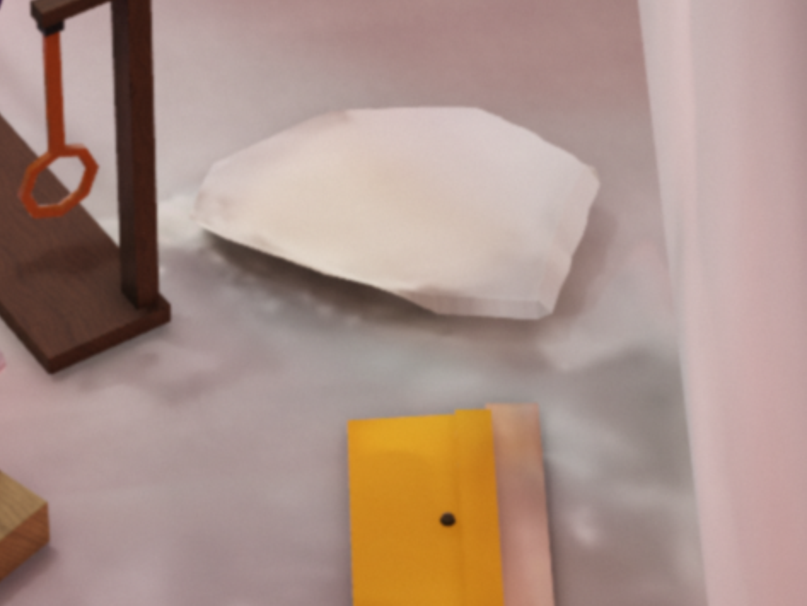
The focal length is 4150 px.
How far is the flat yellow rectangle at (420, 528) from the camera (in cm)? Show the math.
True size ~ 11.6 cm
Opposite edges: (351, 531), (547, 525)
Apparent size = sqrt((547 - 351)**2 + (531 - 525)**2) = 196 px
Distance from the camera = focal length * true size / apparent size = 4150 * 11.6 / 196 = 245.6 cm
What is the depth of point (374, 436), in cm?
250.8
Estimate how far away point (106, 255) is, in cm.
260.9
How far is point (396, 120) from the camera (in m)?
2.66
